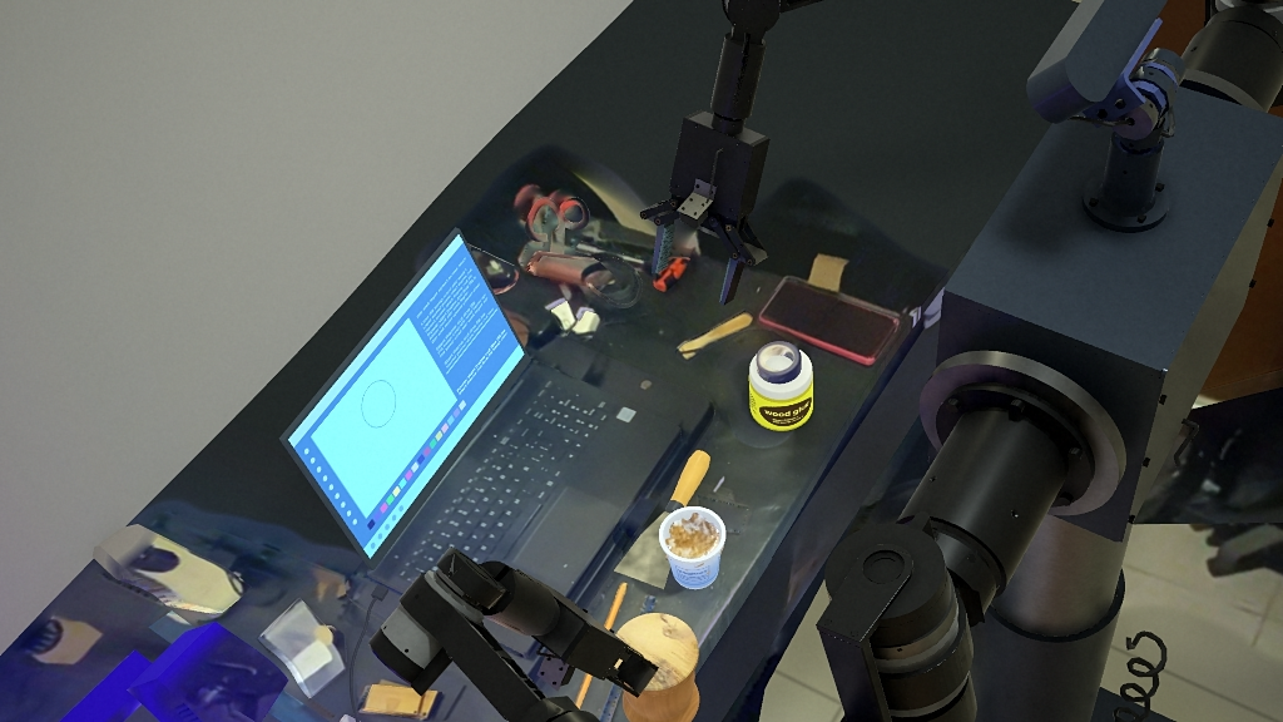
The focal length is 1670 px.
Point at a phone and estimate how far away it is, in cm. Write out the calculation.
Location: (835, 320)
Edge pixels: (770, 298), (888, 346)
Apparent span = √((888 - 770)² + (346 - 298)²) = 127 px
True span ≈ 17.0 cm
Distance from the camera = focal length × true span / apparent span = 1670 × 17.0 / 127 = 223.5 cm
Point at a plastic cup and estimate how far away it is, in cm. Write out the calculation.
Location: (696, 527)
Edge pixels: (692, 506), (692, 588)
Apparent span = 588 - 506 = 82 px
True span ≈ 9.5 cm
Distance from the camera = focal length × true span / apparent span = 1670 × 9.5 / 82 = 193.5 cm
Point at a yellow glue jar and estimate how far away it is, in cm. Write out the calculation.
Location: (787, 409)
Edge pixels: (750, 405), (812, 399)
Apparent span = √((812 - 750)² + (405 - 399)²) = 62 px
True span ≈ 7.6 cm
Distance from the camera = focal length × true span / apparent span = 1670 × 7.6 / 62 = 204.7 cm
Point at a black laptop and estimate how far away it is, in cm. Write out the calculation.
Location: (481, 485)
Edge pixels: (352, 351), (598, 557)
Apparent span = √((598 - 352)² + (557 - 351)²) = 321 px
True span ≈ 36.7 cm
Distance from the camera = focal length × true span / apparent span = 1670 × 36.7 / 321 = 190.9 cm
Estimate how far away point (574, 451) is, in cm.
201.8
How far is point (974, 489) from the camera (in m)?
1.23
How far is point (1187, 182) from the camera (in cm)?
134.7
